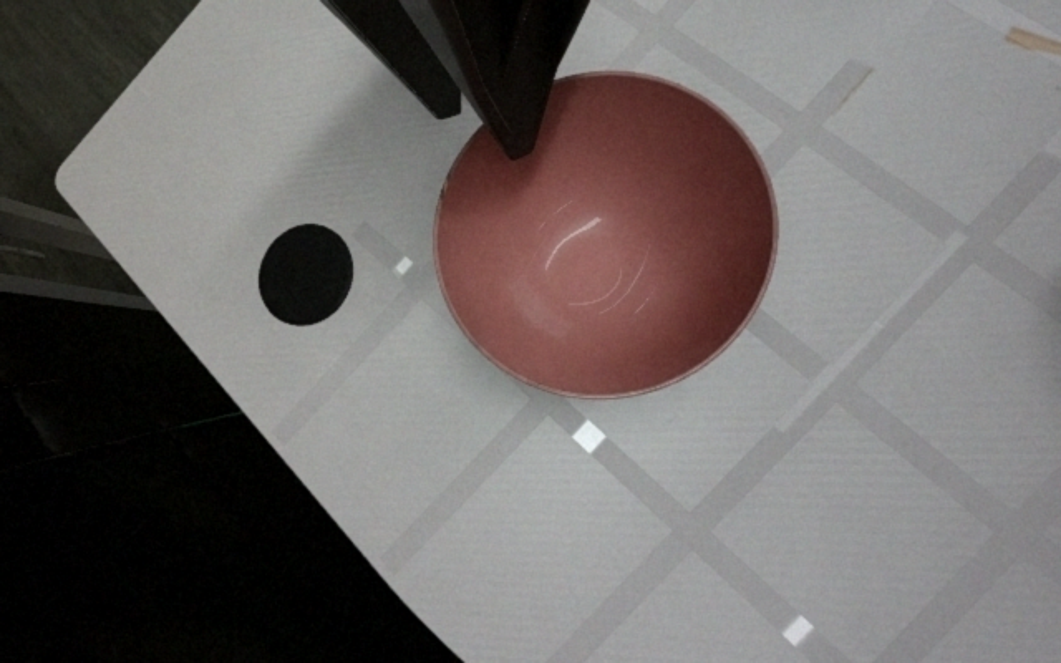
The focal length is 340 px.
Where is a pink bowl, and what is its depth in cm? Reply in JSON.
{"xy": [670, 191], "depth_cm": 15.0}
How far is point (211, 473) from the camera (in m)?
0.432
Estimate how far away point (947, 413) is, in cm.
14.8
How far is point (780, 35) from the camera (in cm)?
17.3
